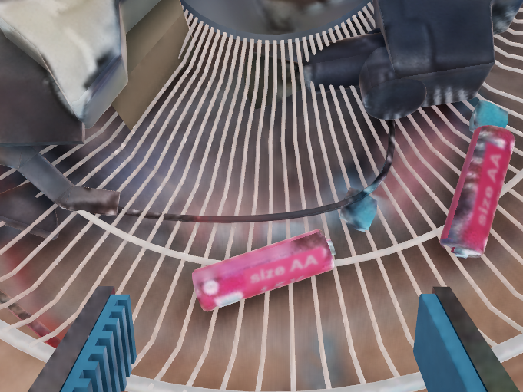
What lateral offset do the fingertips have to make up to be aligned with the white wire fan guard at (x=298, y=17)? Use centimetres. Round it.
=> 1 cm to the right
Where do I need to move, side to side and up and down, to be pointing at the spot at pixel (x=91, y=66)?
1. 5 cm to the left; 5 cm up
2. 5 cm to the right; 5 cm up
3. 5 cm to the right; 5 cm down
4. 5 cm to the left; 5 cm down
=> 1
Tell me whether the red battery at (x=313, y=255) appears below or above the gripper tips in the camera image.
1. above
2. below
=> 1
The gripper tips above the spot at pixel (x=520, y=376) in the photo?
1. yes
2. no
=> 1
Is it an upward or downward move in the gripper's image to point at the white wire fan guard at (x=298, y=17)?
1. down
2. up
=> 2
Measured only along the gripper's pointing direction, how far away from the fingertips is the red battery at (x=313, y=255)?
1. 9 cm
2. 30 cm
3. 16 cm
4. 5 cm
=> 4
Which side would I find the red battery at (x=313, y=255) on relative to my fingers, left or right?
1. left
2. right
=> 2
